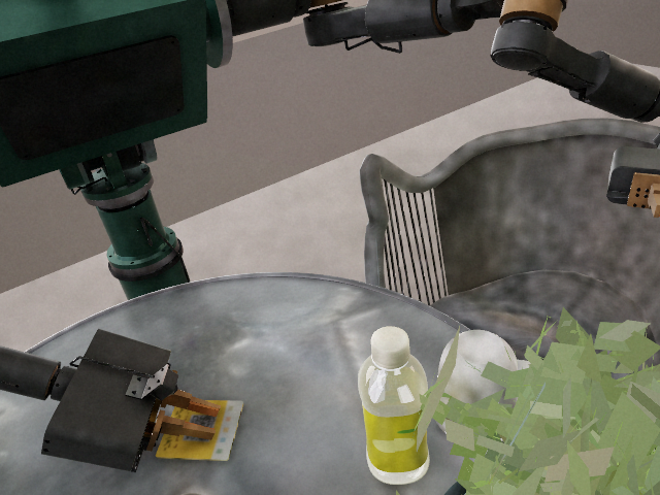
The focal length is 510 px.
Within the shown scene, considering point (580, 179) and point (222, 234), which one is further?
point (222, 234)

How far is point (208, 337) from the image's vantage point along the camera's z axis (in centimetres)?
71.6

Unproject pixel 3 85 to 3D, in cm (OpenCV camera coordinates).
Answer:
(-37.4, -18.6, 57.8)

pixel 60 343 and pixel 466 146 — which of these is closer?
pixel 60 343

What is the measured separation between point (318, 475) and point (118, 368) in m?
0.242

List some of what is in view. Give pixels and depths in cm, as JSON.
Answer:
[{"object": "green plant", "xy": [564, 444], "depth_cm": 23.6}]

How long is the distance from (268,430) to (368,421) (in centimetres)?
16.7

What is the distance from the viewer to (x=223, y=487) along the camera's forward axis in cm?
52.8

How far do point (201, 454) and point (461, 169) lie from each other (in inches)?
29.02

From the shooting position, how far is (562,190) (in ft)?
3.549

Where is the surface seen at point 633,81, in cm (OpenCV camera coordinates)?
(36.9, -20.1, 63.4)

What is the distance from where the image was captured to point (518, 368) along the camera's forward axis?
1.690 feet

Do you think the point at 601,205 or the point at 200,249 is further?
the point at 200,249

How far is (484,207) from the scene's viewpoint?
110.4cm

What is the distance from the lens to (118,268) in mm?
954

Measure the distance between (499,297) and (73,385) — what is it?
2.945ft

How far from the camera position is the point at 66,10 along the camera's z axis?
0.574 m

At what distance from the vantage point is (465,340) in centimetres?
52.7
